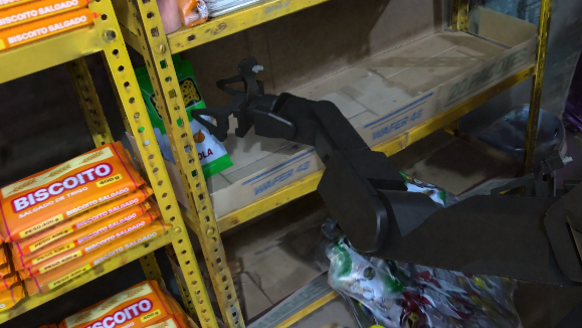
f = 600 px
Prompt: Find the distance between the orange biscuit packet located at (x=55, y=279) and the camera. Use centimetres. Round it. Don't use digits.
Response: ninety centimetres

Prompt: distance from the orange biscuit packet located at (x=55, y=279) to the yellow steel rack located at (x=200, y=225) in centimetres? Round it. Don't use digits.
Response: twenty-five centimetres

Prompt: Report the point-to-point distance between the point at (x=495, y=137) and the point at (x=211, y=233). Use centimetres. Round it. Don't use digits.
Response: one hundred three centimetres

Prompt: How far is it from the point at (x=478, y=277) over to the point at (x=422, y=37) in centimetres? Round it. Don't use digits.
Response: sixty-three centimetres

